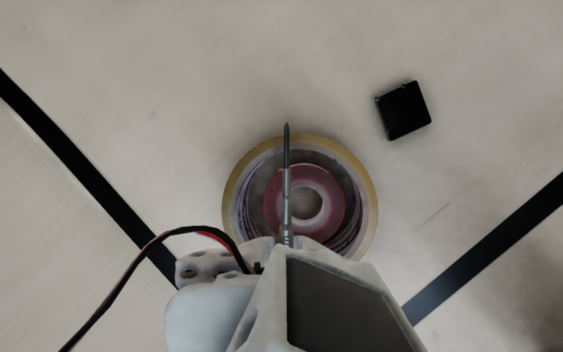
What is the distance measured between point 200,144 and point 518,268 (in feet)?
0.806

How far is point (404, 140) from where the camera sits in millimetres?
236

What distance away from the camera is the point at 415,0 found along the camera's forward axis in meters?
0.227

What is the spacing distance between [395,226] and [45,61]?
286mm

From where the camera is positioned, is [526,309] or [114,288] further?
[526,309]

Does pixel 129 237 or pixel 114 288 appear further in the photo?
pixel 129 237

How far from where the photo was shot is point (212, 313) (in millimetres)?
87

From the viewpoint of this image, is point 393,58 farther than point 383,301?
Yes

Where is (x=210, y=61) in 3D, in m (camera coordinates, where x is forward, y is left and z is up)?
(0.241, 0.051, 0.082)

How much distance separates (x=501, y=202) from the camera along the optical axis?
0.235m

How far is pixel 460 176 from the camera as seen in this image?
0.236 m

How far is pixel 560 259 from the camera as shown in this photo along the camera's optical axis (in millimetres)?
236

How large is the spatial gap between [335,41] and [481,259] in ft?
0.611

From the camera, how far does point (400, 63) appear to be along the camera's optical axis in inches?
9.12

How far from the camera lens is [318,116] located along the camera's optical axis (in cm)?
23.9

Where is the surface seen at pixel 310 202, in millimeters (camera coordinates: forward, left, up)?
(245, -21, -20)

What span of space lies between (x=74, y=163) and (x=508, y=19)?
1.068 ft

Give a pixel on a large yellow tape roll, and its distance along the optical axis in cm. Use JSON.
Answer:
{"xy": [352, 249], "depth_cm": 20.2}
